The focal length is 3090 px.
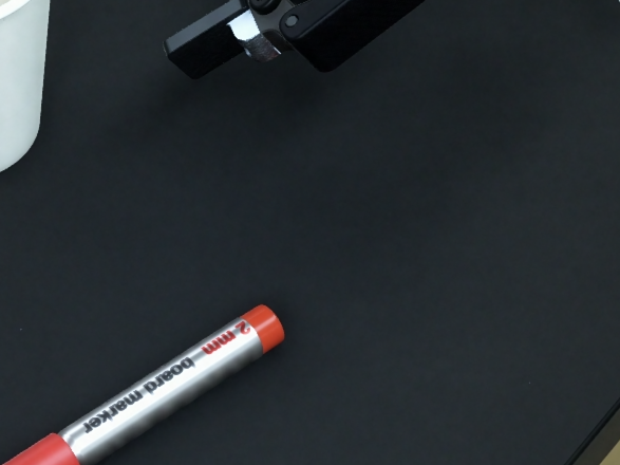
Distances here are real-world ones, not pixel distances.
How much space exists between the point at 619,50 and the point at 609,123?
0.04 metres

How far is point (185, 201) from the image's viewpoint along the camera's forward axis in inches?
47.10

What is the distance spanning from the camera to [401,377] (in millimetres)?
1148

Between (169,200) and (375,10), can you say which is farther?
(169,200)

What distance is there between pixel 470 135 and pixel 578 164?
4.4 centimetres

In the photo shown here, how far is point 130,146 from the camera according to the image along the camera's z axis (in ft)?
3.98

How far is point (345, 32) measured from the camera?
1113 millimetres

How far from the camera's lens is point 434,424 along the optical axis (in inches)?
44.73

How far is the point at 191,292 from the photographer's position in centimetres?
117.1

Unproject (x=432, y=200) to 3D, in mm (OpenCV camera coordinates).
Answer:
(47, -12, 1198)

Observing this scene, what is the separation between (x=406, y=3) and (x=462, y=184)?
0.365 ft

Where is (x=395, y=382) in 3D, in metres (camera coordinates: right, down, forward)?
(0.032, 0.055, 1.147)

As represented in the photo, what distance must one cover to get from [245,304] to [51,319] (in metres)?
0.07

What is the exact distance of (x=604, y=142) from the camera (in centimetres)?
121.6

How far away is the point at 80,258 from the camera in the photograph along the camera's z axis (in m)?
1.18

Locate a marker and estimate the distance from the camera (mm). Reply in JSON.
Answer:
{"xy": [138, 411], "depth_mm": 1118}

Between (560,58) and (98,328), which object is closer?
(98,328)
